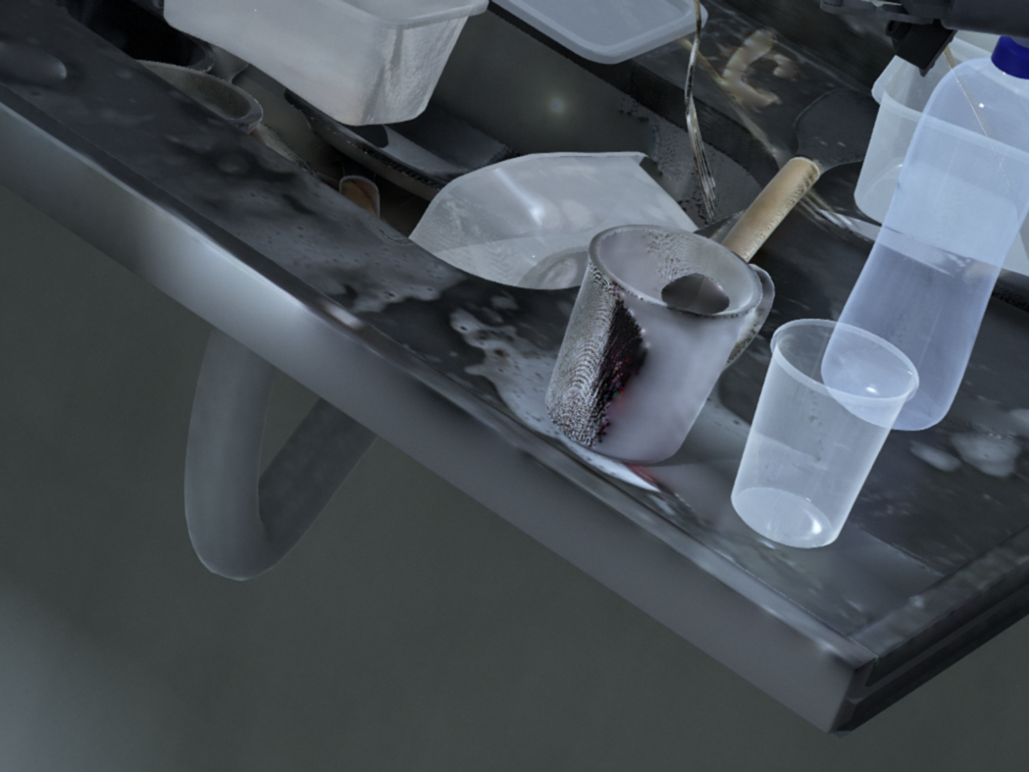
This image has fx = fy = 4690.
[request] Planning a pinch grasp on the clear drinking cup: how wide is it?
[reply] 0.2ft
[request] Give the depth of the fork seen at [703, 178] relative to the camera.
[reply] 7.5ft
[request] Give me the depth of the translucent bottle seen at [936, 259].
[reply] 7.8ft
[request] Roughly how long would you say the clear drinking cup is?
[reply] 0.4ft
